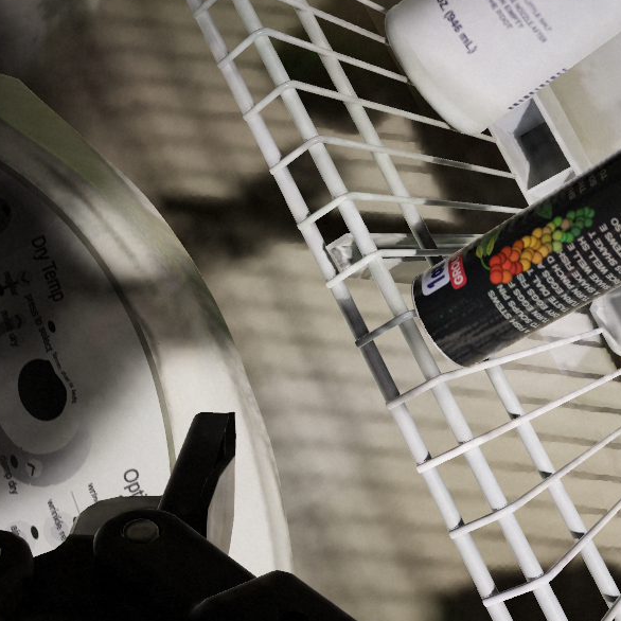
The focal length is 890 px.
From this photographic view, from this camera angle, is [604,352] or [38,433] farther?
[604,352]

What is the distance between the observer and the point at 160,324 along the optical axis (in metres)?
0.46

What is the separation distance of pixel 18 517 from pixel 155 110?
45.4 centimetres

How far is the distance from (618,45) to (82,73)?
1.618ft

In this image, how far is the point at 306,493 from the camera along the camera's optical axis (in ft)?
2.43

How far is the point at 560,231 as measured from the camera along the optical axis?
0.29 meters

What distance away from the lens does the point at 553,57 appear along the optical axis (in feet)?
1.41

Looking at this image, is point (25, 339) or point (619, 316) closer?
point (25, 339)

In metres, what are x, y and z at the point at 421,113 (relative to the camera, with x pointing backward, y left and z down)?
(-0.664, -0.083, -0.146)

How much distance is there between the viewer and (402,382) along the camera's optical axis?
2.253 feet

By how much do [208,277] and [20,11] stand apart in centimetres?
34.8

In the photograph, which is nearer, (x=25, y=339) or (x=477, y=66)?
(x=477, y=66)

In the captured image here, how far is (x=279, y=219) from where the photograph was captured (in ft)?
2.42

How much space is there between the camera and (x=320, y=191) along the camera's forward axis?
0.71 metres

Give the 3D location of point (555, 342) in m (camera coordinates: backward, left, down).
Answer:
(-0.423, -0.116, 0.015)

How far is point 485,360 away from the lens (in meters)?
0.36

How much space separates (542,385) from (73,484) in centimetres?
33.9
